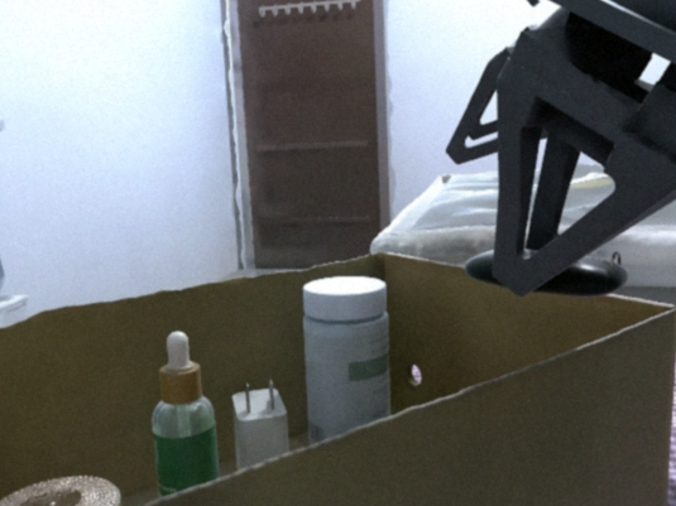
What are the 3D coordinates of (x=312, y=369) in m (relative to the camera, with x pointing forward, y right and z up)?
(0.381, -0.014, -0.067)

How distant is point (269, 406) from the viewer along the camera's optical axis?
1.175ft

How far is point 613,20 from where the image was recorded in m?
0.17

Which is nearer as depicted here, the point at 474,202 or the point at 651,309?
the point at 651,309

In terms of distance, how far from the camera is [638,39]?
167 mm

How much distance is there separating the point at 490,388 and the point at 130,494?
234mm

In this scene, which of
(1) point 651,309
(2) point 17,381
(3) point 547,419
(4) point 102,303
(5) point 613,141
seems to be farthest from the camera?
(4) point 102,303

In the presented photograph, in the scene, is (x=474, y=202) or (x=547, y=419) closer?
(x=547, y=419)

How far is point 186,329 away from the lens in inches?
14.68

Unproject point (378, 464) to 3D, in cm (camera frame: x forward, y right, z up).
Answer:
(18.9, 1.2, -6.1)

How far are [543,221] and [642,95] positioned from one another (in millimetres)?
59

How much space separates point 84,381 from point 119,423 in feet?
0.10

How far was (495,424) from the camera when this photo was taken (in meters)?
0.22

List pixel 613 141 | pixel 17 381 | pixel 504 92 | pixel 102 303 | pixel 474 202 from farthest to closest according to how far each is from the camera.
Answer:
pixel 474 202
pixel 102 303
pixel 17 381
pixel 504 92
pixel 613 141

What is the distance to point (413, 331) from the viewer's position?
431 millimetres

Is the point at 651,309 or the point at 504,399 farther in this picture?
the point at 651,309

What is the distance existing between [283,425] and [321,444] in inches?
7.03

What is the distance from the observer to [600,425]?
259 millimetres

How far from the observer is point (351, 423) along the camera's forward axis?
14.81 inches

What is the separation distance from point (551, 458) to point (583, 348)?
0.04 meters

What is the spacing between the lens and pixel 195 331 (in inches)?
14.81

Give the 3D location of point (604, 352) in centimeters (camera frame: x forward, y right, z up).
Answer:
(25.2, 10.3, -3.9)

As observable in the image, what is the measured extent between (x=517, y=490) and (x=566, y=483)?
32 millimetres
